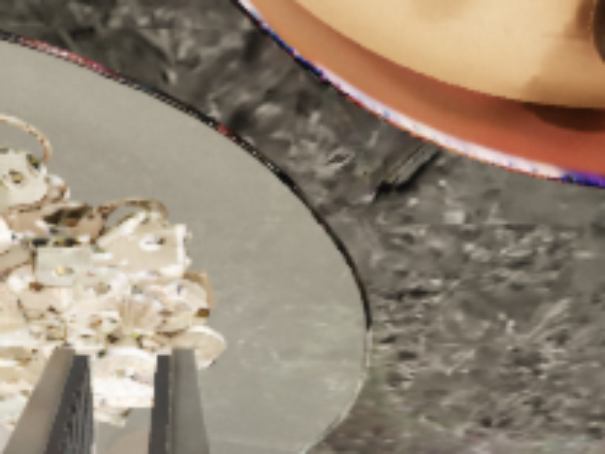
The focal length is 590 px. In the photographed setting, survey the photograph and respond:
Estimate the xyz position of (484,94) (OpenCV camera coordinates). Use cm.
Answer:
(3.6, -2.8, 13.0)

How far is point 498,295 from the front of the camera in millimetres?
186

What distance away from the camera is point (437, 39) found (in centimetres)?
12.0

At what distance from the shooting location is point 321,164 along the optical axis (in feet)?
0.47

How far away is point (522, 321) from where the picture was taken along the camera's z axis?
0.20 metres

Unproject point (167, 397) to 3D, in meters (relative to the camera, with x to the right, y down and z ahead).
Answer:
(-0.024, 0.029, 0.101)

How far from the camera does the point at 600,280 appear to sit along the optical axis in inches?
7.29

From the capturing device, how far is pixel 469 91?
12.8 centimetres

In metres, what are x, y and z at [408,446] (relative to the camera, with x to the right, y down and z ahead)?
(0.037, 0.085, 0.246)

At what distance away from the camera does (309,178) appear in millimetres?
145

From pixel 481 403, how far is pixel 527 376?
0.064ft

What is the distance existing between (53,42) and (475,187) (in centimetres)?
10.5

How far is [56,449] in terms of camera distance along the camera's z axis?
0.09 metres

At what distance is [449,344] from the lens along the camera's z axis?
20.1 cm

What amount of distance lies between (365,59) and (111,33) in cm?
5.0
